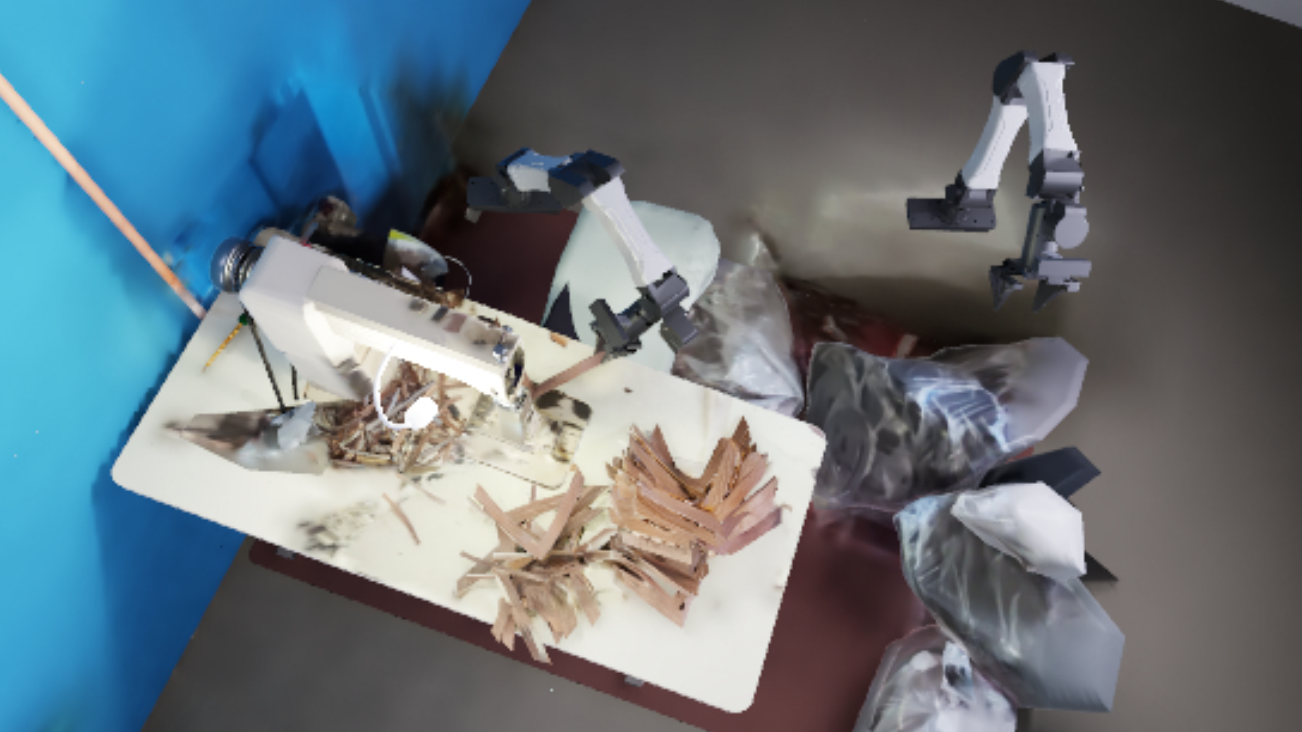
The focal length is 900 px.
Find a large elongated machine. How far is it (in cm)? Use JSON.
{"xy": [305, 302], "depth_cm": 132.5}
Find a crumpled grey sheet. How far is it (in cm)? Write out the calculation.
Location: (297, 443)
Endpoints: (263, 409), (268, 470)
Apparent size = sqrt((268 - 263)^2 + (470 - 409)^2) = 61 px
Physical size ≈ 11.9 cm
Distance = focal length * physical size / apparent size = 900 * 11.9 / 61 = 175.6 cm
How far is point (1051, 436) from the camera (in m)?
2.650
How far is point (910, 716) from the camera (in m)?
2.084
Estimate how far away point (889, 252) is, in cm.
281.7
